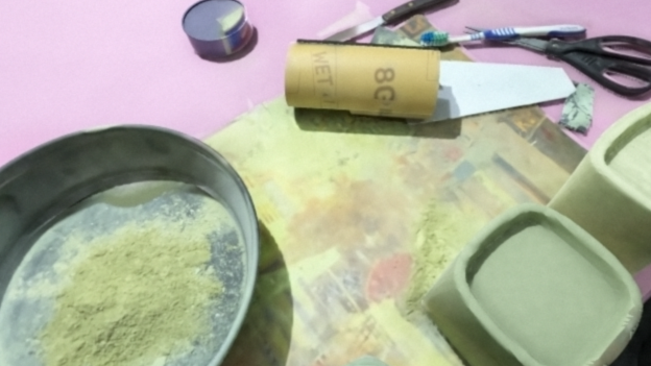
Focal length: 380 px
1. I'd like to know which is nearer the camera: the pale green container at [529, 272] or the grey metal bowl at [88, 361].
the pale green container
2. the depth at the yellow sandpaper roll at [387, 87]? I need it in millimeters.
322 millimeters
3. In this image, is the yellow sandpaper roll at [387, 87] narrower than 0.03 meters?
no
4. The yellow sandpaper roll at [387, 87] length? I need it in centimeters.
13.0 centimeters
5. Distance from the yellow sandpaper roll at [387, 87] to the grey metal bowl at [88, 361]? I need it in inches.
11.6 inches
